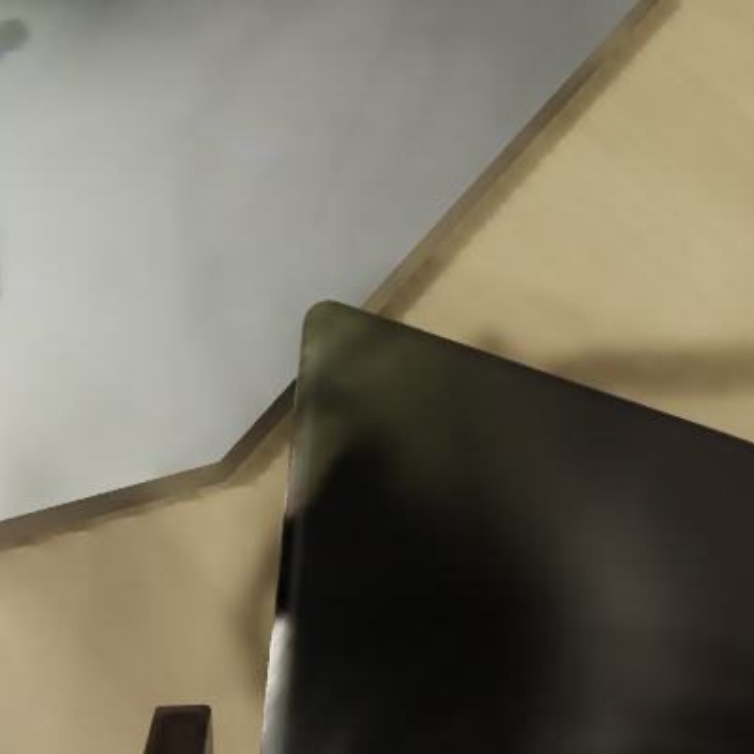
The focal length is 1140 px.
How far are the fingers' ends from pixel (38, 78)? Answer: That's about 15.1 cm.
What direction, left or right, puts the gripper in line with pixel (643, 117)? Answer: Right, that's it.
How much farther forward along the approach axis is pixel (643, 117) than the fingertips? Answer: Estimated 8.5 cm.
